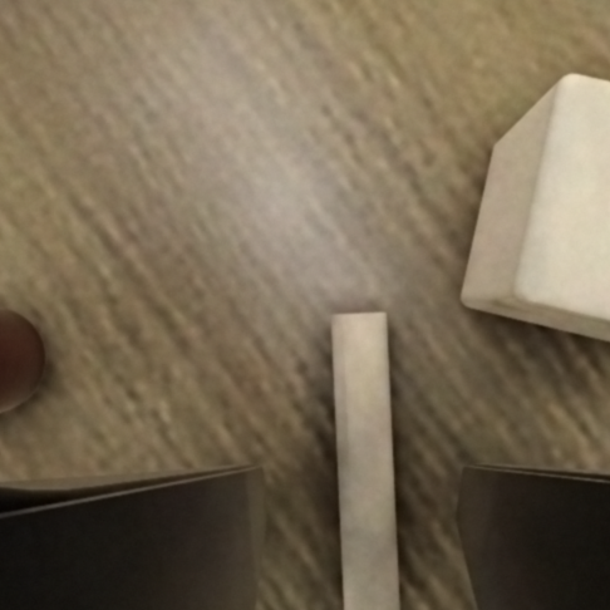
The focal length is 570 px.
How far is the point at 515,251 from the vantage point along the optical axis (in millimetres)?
70

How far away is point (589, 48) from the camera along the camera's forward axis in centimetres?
9.6

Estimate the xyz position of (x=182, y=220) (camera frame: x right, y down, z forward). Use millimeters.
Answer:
(-20, -14, 97)

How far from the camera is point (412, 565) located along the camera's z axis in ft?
0.311

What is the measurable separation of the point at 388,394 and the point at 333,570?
32mm

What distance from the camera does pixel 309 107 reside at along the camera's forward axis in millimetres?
97

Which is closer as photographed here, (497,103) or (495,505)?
(495,505)

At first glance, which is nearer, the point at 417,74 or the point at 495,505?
the point at 495,505

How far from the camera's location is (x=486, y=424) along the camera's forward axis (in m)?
0.095

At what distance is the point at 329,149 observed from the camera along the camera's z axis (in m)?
0.097

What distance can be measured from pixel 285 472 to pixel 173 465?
0.019 meters

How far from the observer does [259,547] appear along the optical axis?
0.271 ft

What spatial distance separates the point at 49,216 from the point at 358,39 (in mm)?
60

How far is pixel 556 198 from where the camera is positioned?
2.63 inches

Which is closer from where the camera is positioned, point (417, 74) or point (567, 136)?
point (567, 136)

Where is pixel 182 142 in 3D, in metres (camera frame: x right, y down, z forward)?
(-0.020, -0.027, 0.097)

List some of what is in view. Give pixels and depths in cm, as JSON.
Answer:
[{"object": "wooden dowel", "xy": [364, 609], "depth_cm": 8.6}]
